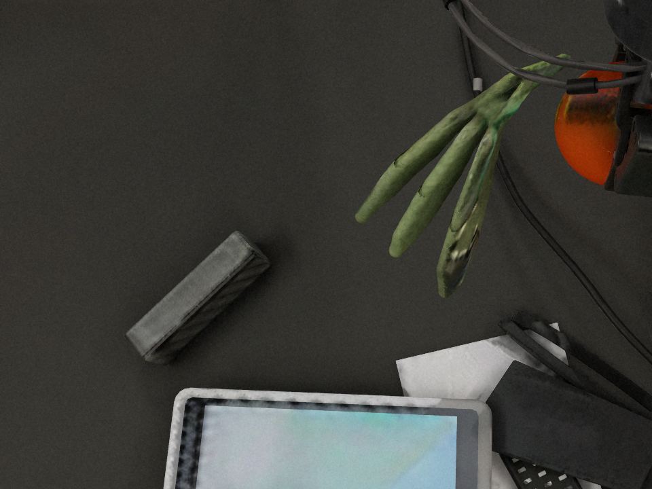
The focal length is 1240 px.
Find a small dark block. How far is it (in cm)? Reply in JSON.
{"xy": [201, 297], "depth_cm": 102.0}
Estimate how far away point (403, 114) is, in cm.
108.5
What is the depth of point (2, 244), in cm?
110.9
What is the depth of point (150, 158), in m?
1.106
